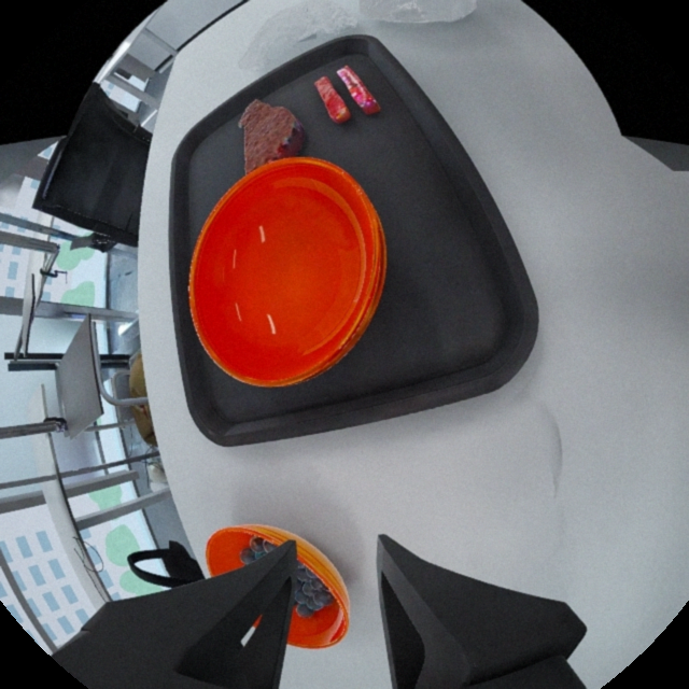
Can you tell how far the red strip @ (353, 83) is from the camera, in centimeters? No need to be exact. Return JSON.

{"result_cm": 21}

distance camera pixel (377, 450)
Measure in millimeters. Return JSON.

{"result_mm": 218}

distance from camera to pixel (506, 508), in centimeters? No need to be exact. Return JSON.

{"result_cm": 18}

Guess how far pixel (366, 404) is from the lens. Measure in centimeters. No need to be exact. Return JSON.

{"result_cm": 20}

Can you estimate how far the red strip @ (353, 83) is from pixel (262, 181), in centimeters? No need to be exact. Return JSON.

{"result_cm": 16}

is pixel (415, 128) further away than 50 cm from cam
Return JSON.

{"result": false}

